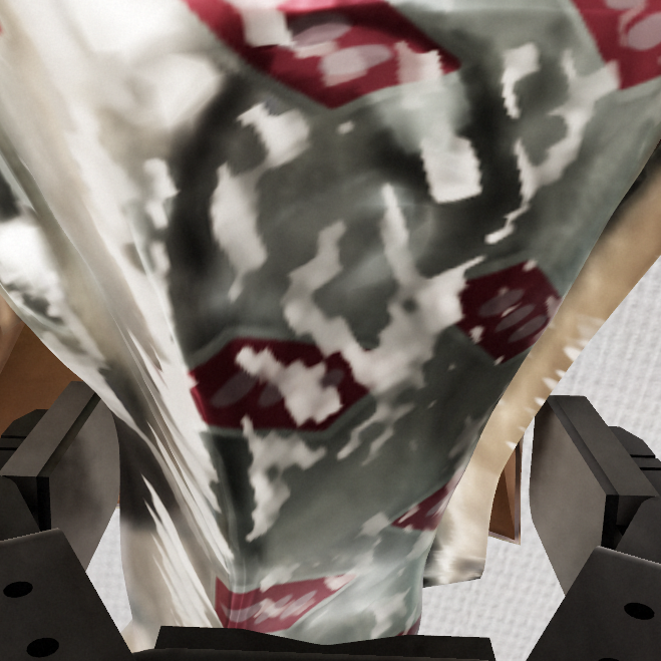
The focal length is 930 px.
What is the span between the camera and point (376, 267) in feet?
0.302

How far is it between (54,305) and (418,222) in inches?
1.94

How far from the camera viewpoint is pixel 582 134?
0.088 metres

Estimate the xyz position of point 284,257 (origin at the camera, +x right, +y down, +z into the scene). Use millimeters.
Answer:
(-4, -7, 87)

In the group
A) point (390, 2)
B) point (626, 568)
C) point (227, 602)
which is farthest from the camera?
point (227, 602)

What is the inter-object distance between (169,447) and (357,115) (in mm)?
50

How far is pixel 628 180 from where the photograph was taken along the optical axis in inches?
3.84

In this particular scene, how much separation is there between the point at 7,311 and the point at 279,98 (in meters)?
0.166

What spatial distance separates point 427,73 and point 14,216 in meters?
0.057

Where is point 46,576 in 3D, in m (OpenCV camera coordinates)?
(-0.025, 0.022, 0.084)

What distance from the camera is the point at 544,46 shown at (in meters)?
0.079

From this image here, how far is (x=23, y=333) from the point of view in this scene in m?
0.279

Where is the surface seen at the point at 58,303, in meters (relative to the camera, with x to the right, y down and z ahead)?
(-0.034, -0.003, 0.114)

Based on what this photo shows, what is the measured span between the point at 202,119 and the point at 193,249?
0.043 ft

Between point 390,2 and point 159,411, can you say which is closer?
point 390,2

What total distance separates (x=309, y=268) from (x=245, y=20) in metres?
0.027

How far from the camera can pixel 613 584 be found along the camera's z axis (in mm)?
86

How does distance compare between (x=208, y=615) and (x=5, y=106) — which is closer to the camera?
(x=5, y=106)

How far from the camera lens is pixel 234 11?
6.8 cm

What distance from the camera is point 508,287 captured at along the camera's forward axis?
99 millimetres

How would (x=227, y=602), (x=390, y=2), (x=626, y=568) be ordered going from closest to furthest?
(x=390, y=2), (x=626, y=568), (x=227, y=602)

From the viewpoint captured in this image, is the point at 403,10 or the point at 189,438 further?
the point at 189,438

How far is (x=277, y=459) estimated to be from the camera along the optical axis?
0.328 ft
